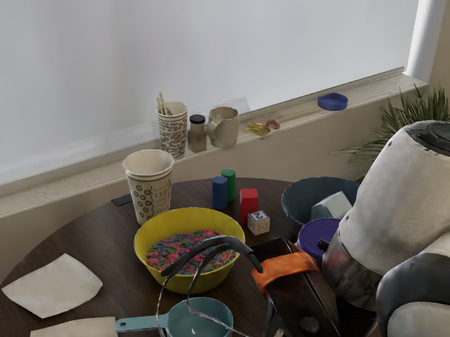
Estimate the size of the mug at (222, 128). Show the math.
Actual size ≈ 12.9 cm
Edges: (222, 106), (222, 148)
Apparent size = 148 − 106 = 42 px
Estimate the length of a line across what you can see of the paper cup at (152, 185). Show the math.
Actual size ≈ 7.6 cm
Edges: (130, 191), (171, 180)
Apparent size = √((171 − 130)² + (191 − 180)²) = 42 px
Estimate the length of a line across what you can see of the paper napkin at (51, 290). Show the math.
Actual size ≈ 11.5 cm
Edges: (22, 306), (89, 270)
Apparent size = √((89 − 22)² + (306 − 270)²) = 76 px
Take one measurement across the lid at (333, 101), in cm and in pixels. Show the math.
Actual size ≈ 11.3 cm
Edges: (317, 101), (348, 101)
Apparent size = 348 − 317 = 31 px
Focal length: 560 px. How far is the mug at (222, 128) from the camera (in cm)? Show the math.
Distance from the camera = focal length × actual size / apparent size = 560 × 12.9 / 42 = 172.0 cm
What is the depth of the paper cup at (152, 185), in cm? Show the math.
Distance from the camera = focal length × actual size / apparent size = 560 × 7.6 / 42 = 101.3 cm
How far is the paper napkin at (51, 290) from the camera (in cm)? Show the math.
Distance from the camera = focal length × actual size / apparent size = 560 × 11.5 / 76 = 84.7 cm
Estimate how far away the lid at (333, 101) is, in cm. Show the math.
Distance from the camera = focal length × actual size / apparent size = 560 × 11.3 / 31 = 204.1 cm
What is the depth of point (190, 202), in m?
1.096
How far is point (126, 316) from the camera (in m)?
0.835
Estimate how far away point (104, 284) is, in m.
0.896
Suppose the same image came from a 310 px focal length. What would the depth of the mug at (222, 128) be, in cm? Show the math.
Distance from the camera = focal length × actual size / apparent size = 310 × 12.9 / 42 = 95.2 cm
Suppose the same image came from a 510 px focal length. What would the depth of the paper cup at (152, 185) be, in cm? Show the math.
Distance from the camera = focal length × actual size / apparent size = 510 × 7.6 / 42 = 92.3 cm
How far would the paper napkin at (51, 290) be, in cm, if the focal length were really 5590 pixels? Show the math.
Distance from the camera = focal length × actual size / apparent size = 5590 × 11.5 / 76 = 845.9 cm
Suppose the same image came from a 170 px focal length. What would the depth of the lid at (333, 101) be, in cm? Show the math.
Distance from the camera = focal length × actual size / apparent size = 170 × 11.3 / 31 = 62.0 cm
